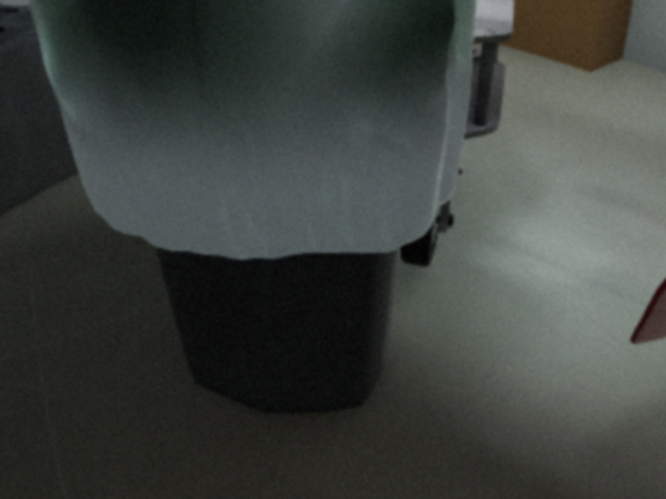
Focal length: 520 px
Which is further off, the point at [327, 282] or the point at [201, 53]?
a) the point at [201, 53]
b) the point at [327, 282]
-> b
distance from camera to the point at [208, 350]?
a) 620 millimetres
b) 316 millimetres
-> a
Is the separation between the point at [246, 211] and the camera under 200 millimetres?
a) No
b) Yes
-> a
Please compare the point at [208, 274] and the point at [325, 130] and say which is nearer to the camera.
a) the point at [208, 274]
b) the point at [325, 130]
-> b
Can you tell how far the point at [420, 55] is from the camera?
a) 239 millimetres
b) 342 millimetres
-> b
how far away is the point at [325, 130] from the point at [420, 55]
a) 29 millimetres
b) 153 millimetres
c) 50 millimetres
d) 87 millimetres
-> d
Measure the straight-line distance from the point at [208, 350] to the point at [208, 274].
a) 61 millimetres
b) 133 millimetres
c) 288 millimetres
-> b
